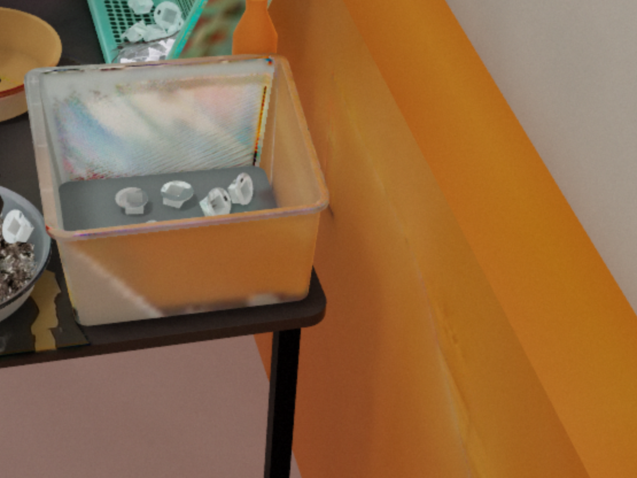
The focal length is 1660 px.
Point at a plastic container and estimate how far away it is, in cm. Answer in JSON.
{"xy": [117, 267], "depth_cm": 168.3}
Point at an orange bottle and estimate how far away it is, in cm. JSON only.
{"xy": [257, 23], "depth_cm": 191.4}
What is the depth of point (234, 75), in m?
1.92
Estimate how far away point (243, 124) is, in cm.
195.1
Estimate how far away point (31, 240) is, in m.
1.81
